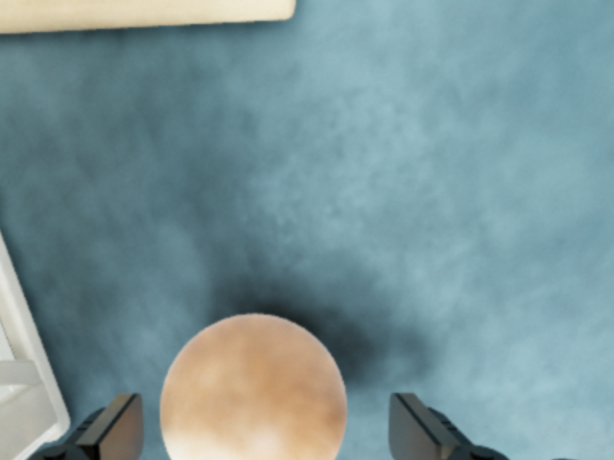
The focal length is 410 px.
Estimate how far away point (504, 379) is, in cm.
15.0
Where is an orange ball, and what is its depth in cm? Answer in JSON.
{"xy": [264, 446], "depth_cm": 11.1}
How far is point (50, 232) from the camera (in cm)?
17.9
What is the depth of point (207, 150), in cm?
15.4
